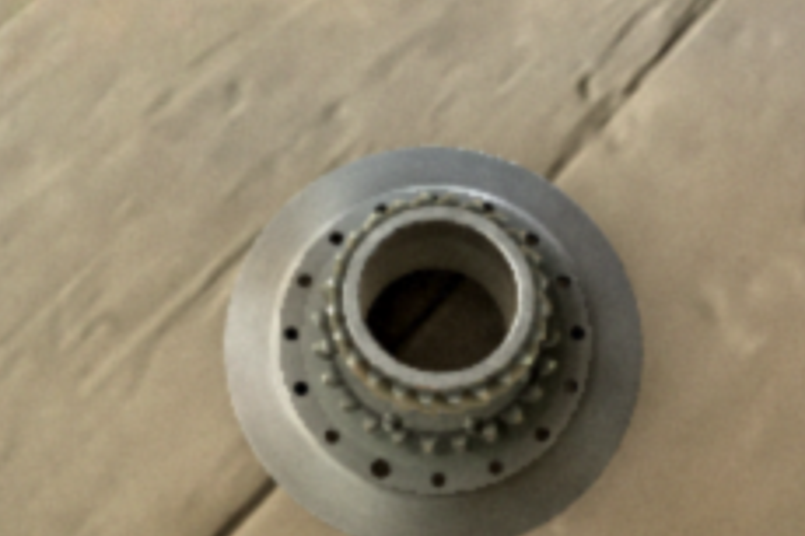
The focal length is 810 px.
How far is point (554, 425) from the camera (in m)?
0.195
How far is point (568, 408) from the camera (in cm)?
19.7
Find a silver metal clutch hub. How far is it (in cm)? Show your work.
Position in the image: (593, 299)
Opposite edges: (224, 350), (643, 350)
Span in the image = 643 - 224 = 419 px
Physical span: about 10.9 cm
Depth = focal length * physical span / span in the image = 810 * 10.9 / 419 = 21.1 cm
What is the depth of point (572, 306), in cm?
20.8
